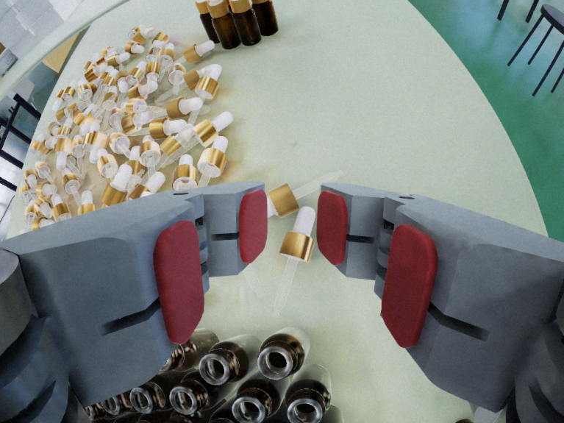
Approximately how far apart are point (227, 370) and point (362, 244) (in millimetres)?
81

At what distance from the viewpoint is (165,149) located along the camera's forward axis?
0.203 m

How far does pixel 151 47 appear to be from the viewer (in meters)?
0.277

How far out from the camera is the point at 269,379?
0.396 feet

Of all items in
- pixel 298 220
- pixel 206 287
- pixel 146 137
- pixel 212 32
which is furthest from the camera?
pixel 212 32

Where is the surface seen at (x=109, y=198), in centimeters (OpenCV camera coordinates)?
(-13.3, -1.0, 17.9)

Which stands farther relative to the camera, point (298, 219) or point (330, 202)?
point (298, 219)

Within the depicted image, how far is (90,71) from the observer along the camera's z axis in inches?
10.69

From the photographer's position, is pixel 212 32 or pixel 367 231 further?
pixel 212 32

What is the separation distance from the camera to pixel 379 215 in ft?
0.321

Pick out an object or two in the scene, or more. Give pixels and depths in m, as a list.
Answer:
- gold dropper cap (298,248): 0.159 m
- dark brown bottle (237,351): 0.122 m
- capped amber bottle (224,25): 0.231 m

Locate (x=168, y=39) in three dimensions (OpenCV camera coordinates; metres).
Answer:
(-0.155, -0.235, 0.294)

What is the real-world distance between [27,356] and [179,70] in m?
0.282

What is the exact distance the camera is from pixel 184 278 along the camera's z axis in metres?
0.063

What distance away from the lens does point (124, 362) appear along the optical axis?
1.78 inches

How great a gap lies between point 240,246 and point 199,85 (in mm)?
182

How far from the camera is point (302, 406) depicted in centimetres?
10.6

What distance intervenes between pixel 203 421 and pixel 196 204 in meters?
0.121
